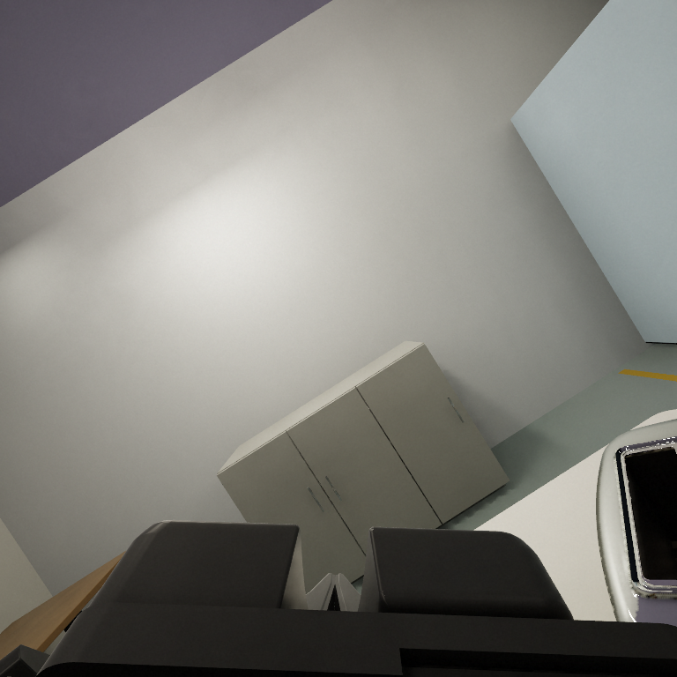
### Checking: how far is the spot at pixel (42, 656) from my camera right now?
Roughly 0.40 m

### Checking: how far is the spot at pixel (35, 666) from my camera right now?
Roughly 0.37 m

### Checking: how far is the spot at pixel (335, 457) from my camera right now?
Roughly 1.78 m

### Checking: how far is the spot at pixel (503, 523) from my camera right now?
Roughly 0.63 m

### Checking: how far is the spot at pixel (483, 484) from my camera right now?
Roughly 1.80 m

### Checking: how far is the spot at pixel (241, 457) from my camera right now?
Roughly 1.79 m

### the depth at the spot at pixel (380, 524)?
Roughly 1.79 m

